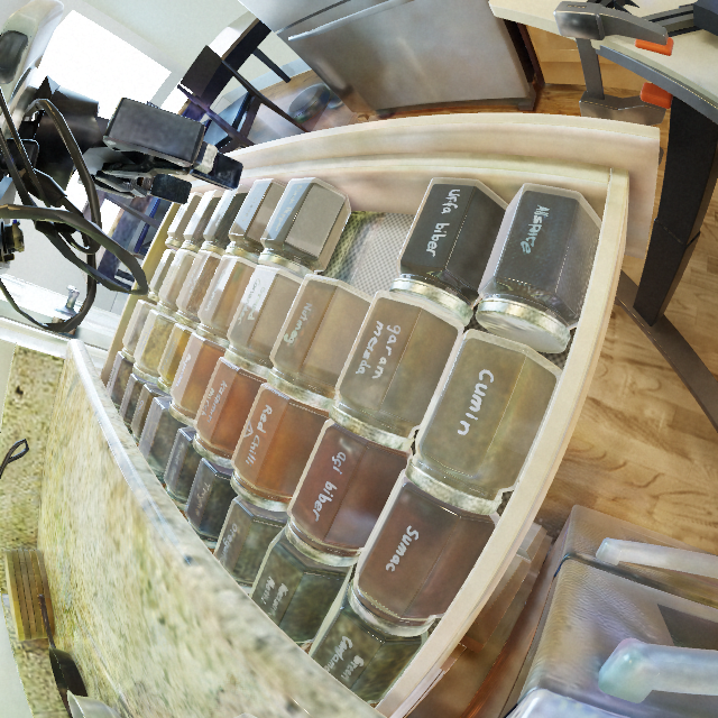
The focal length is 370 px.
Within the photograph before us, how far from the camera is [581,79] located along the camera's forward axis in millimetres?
995

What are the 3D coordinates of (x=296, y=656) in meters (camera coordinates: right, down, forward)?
(-0.033, 0.160, 0.152)

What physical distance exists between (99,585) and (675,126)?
0.800 meters

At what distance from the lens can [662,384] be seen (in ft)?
2.427

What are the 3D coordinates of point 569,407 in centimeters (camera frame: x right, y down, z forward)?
(10.5, 2.4, 16.4)

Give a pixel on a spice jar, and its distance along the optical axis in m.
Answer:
(306,224), 0.351 m

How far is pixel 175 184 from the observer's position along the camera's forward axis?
27.7 centimetres

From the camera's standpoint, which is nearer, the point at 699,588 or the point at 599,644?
the point at 599,644

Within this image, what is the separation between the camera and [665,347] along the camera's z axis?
2.203 ft

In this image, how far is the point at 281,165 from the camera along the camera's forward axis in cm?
37.8

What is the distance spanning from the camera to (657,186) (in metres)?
0.818

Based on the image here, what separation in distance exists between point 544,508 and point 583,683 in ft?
2.812

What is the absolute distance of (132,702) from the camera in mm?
204

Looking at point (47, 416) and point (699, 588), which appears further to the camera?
point (47, 416)

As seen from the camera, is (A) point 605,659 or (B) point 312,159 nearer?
(A) point 605,659

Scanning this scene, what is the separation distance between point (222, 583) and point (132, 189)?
299 millimetres

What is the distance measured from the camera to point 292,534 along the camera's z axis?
0.824 ft

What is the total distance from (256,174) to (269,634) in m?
0.458
